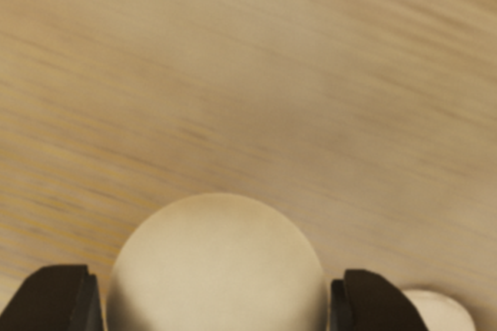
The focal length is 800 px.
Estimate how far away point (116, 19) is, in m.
0.194
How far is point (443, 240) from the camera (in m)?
0.228
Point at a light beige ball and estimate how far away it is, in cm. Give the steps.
Position in the image: (261, 294)
Edge pixels: (105, 308), (329, 308)
Span in the image = 329 - 105 = 224 px
Physical span ~ 3.9 cm
Depth = focal length * physical span / span in the image = 800 * 3.9 / 224 = 13.9 cm
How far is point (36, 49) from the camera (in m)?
0.198
